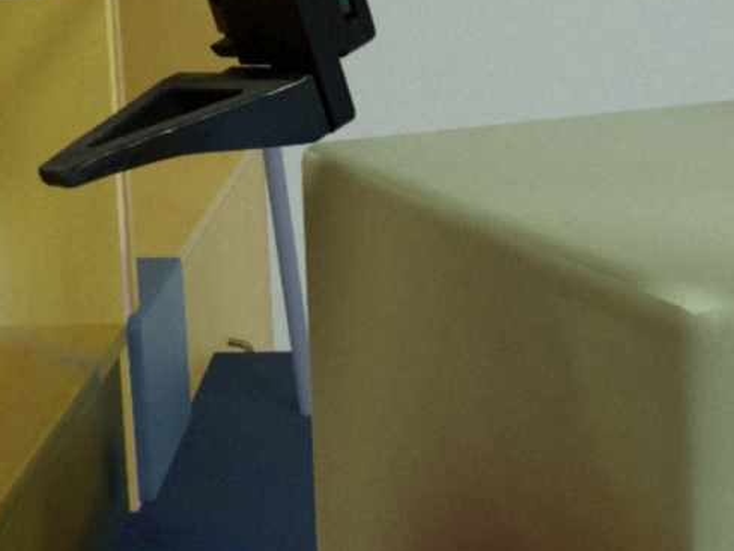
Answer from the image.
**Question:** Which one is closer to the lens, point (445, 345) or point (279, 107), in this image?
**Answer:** point (445, 345)

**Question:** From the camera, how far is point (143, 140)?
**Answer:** ~15.4 in

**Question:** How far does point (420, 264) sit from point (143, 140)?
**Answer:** ~4.7 in

